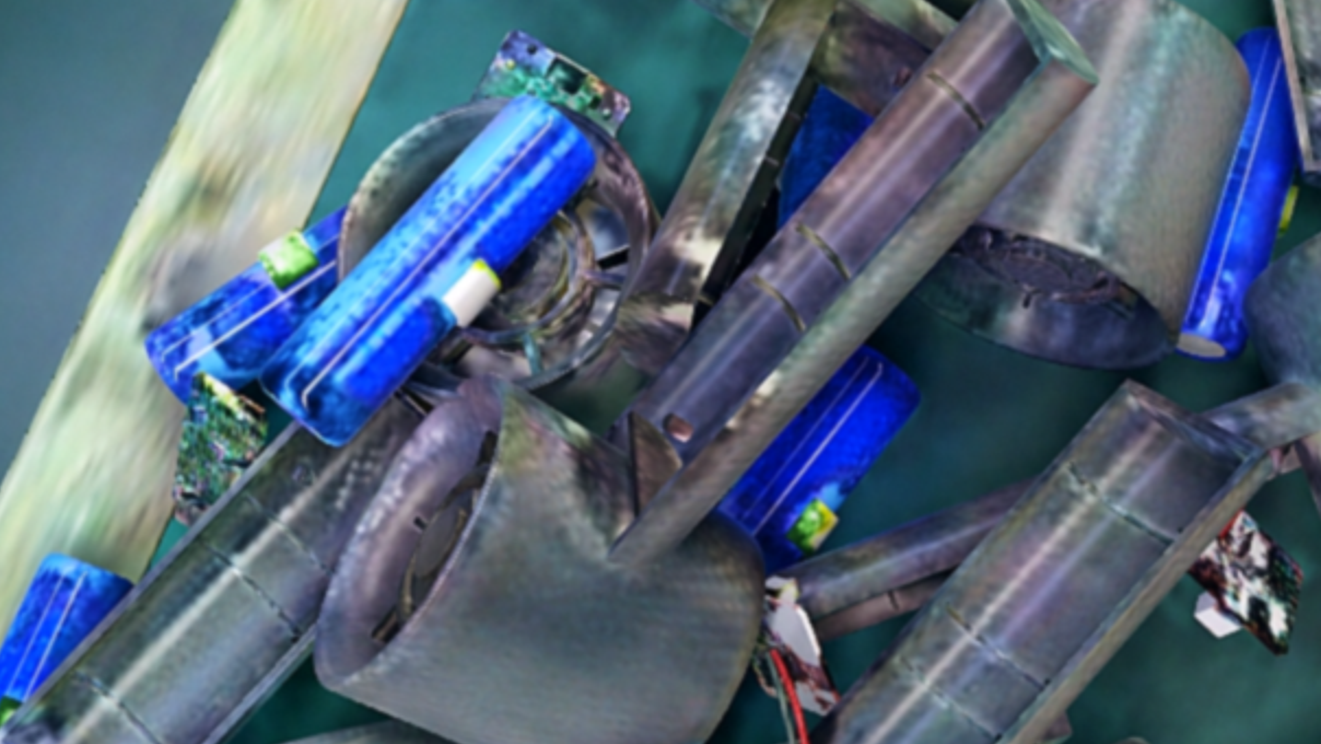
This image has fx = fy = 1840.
Input: Please work out how wide the blue battery near <364, 340> is.
Options: 0.031m | 0.019m
Output: 0.019m
Input: Distance of the blue battery near <364, 340> from the lens?
Options: 0.767m | 0.281m | 0.464m
Output: 0.281m
Input: length the blue battery near <364, 340> please
Options: 0.007m | 0.015m | 0.063m | 0.031m
Output: 0.063m
